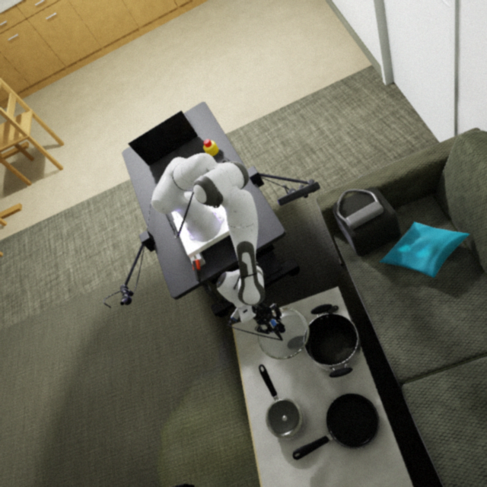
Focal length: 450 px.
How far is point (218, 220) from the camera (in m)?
2.06
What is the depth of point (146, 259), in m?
3.26
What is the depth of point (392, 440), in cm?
169.2
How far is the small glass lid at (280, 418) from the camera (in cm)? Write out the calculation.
Real size ≈ 15.0 cm
Edge pixels: (265, 418), (302, 418)
Size in the image = 302 - 265 = 37 px
Depth = focal length * real size / size in the image = 450 * 15.0 / 37 = 182.4 cm
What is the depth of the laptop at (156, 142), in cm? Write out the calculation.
Real size ≈ 34.0 cm
Edge pixels: (138, 154), (190, 122)
Size in the image = sqrt((190 - 138)^2 + (154 - 122)^2) = 61 px
Depth = focal length * real size / size in the image = 450 * 34.0 / 61 = 250.8 cm
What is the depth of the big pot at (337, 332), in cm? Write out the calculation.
Real size ≈ 23.9 cm
Edge pixels: (311, 321), (354, 362)
Size in the image = sqrt((354 - 311)^2 + (362 - 321)^2) = 59 px
Depth = focal length * real size / size in the image = 450 * 23.9 / 59 = 182.3 cm
